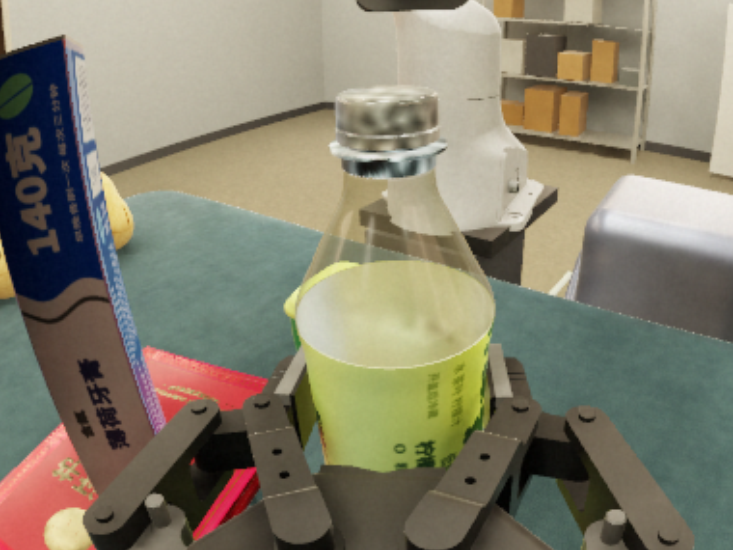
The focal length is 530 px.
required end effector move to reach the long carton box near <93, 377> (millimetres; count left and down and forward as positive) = (156, 27, 23)
